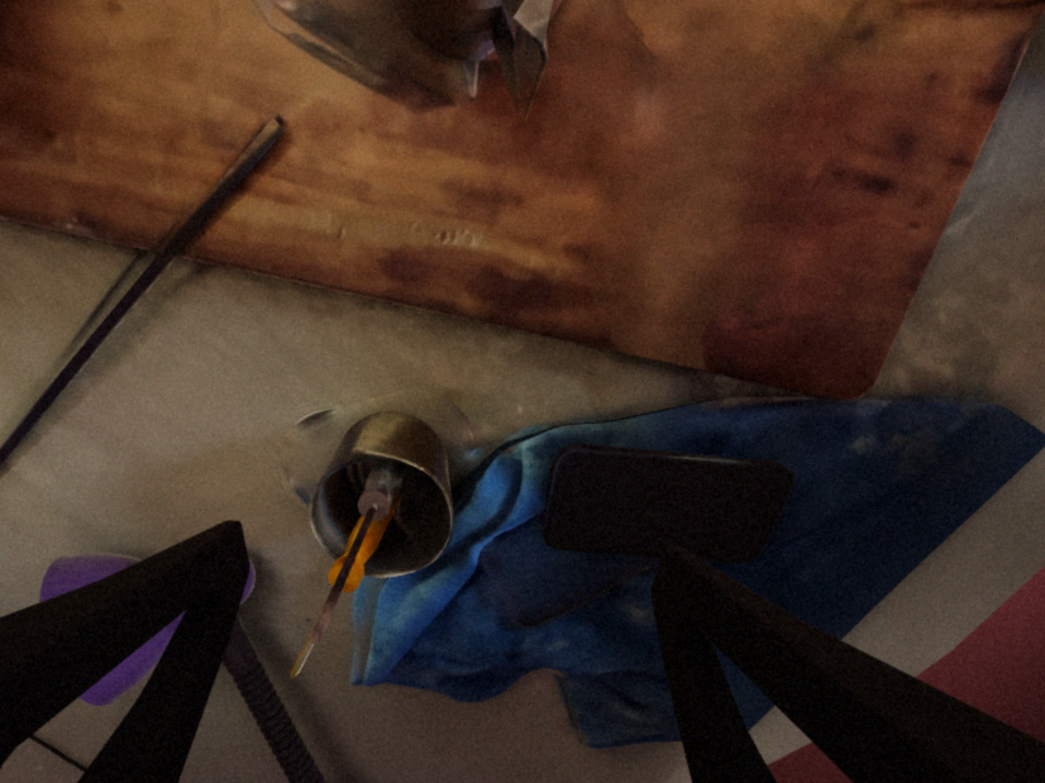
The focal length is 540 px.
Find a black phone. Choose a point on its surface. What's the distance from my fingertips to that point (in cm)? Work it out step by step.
Where the fingertips would meet: pixel (450, 557), depth ≈ 11.6 cm
Black phone: pixel (664, 505), depth ≈ 35.4 cm
Ahead = object depth − fingertip depth = 35.4 − 11.6 = 23.8 cm
Right of the fingertips ≈ 14.2 cm
Down from the fingertips ≈ 1.2 cm
Distance = √(ahead² + right² + down²) = √(23.8² + 14.2² + 1.2²) = 27.7 cm
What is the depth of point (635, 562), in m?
0.386
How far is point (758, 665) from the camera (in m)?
0.078
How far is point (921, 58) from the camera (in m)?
0.282
